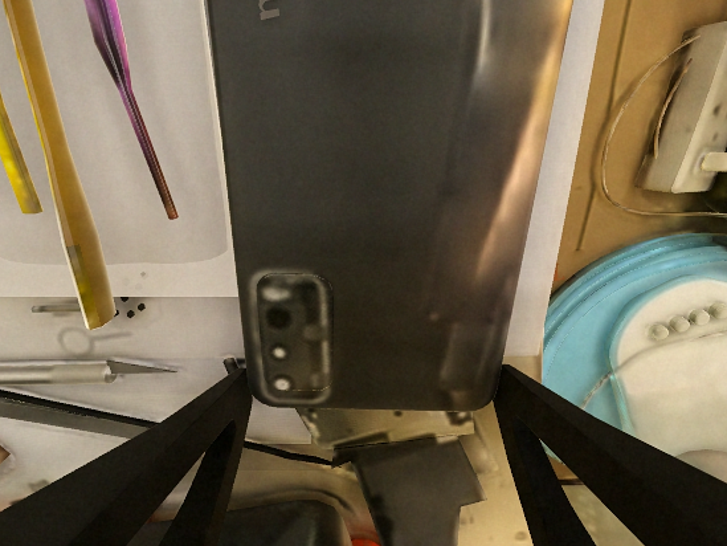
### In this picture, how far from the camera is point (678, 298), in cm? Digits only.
30.9

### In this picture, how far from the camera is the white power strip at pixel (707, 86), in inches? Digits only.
10.0

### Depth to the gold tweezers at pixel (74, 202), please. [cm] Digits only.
9.1

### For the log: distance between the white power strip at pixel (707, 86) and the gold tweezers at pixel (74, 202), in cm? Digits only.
37.9

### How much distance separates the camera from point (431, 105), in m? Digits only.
0.078

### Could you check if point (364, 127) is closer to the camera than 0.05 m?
no

